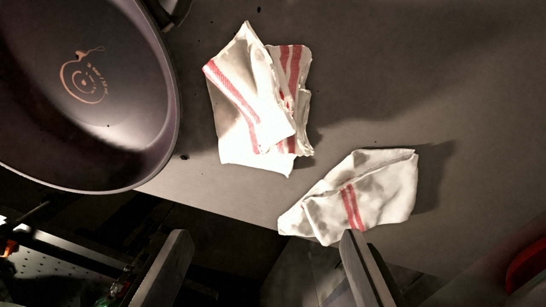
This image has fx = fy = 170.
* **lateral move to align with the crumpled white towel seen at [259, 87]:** 0.5 inches left
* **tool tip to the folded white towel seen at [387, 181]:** 11.0 inches
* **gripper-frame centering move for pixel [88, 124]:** 11.2 inches left; 0.4 inches down
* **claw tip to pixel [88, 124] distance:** 13.3 inches
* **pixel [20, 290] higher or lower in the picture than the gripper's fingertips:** lower
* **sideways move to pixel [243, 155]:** 1.6 inches left
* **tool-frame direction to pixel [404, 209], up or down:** down
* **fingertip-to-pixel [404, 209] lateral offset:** 9.8 inches right
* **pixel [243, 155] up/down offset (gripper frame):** 1.7 inches down
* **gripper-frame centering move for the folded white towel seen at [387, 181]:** 8.1 inches right; 4.2 inches down
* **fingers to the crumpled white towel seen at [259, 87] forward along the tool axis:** 5.3 inches
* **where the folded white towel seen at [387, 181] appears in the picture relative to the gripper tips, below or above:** above
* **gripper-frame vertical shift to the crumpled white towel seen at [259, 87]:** 2.1 inches up
